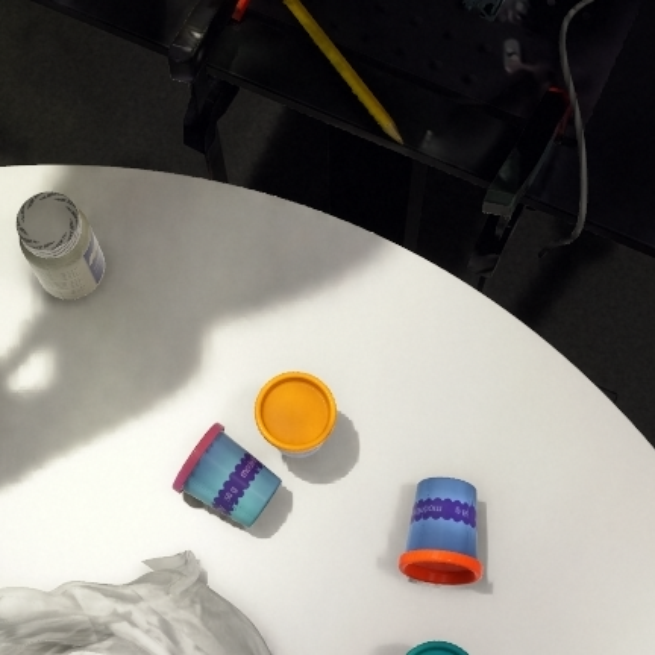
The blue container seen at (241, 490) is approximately 5 cm in width.
